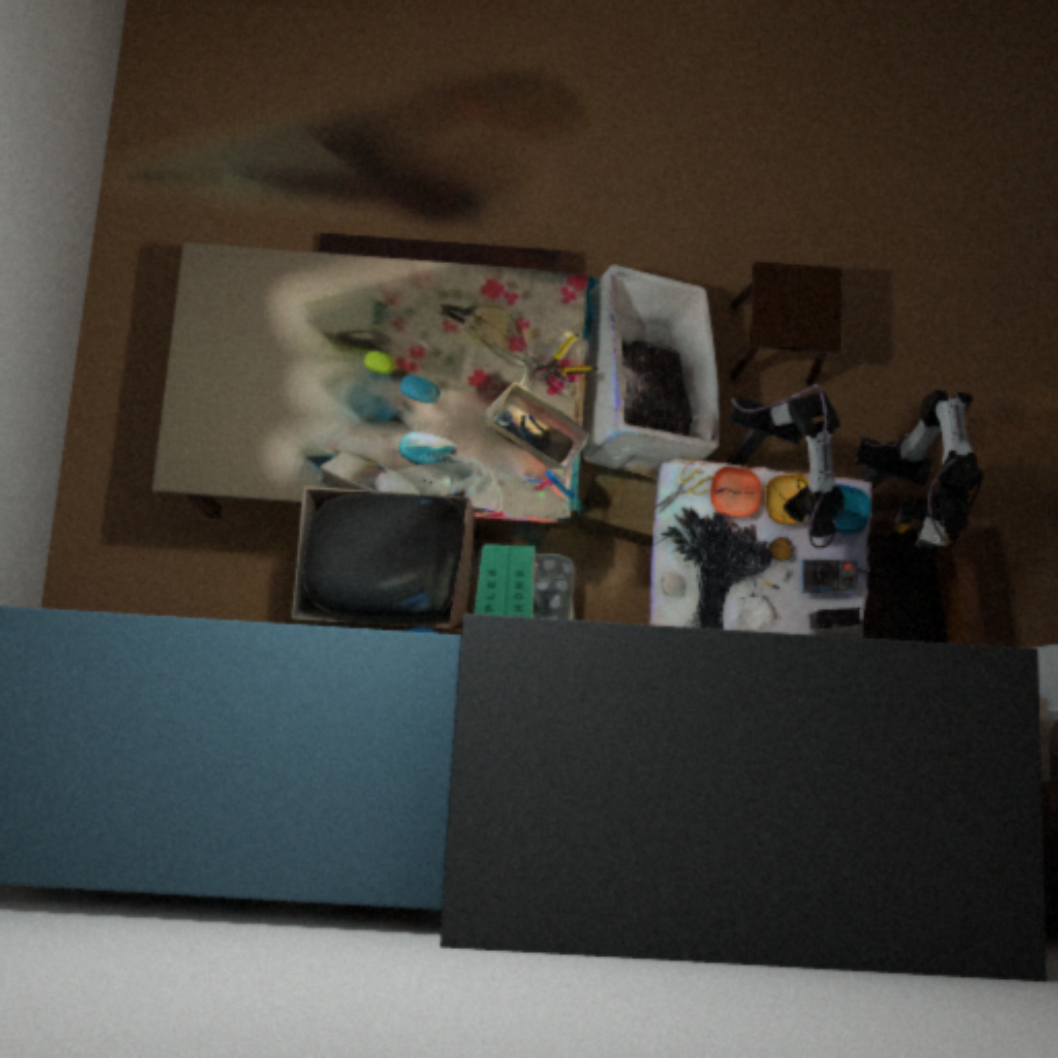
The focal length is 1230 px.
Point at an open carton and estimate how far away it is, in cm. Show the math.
Position in the image: (567, 434)
Endpoints: (496, 399), (578, 455)
Apparent span = sqrt((578 - 496)^2 + (455 - 399)^2) = 99 px
True span ≈ 28.3 cm
Distance from the camera = focal length * true span / apparent span = 1230 * 28.3 / 99 = 351.6 cm
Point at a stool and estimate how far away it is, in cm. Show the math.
Position in the image: (815, 319)
Endpoints: (752, 323), (840, 325)
Apparent span = sqrt((840 - 752)^2 + (325 - 323)^2) = 88 px
True span ≈ 27.7 cm
Distance from the camera = focal length * true span / apparent span = 1230 * 27.7 / 88 = 387.2 cm
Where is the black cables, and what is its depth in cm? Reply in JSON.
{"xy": [643, 368], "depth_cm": 381.7}
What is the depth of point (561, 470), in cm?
342.3
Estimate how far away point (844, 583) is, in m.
3.420
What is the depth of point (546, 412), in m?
3.479
